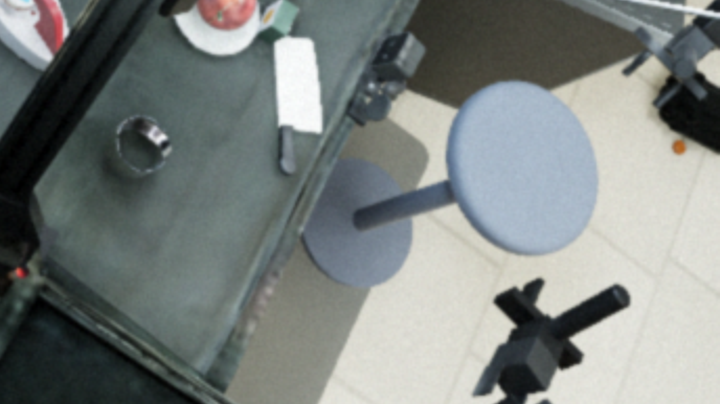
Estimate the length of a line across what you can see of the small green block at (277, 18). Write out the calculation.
Actual size ~ 5.2 cm
Endpoints: (265, 43), (287, 0)
Size in the image = sqrt((287 - 265)**2 + (43 - 0)**2) = 48 px
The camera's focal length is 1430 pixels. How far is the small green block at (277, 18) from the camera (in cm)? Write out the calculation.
Depth = focal length * actual size / size in the image = 1430 * 5.2 / 48 = 154.9 cm
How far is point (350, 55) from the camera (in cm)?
155.7
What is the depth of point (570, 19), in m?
2.146
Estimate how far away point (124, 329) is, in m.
1.345
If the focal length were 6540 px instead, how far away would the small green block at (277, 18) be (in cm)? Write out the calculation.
Depth = focal length * actual size / size in the image = 6540 * 5.2 / 48 = 708.5 cm
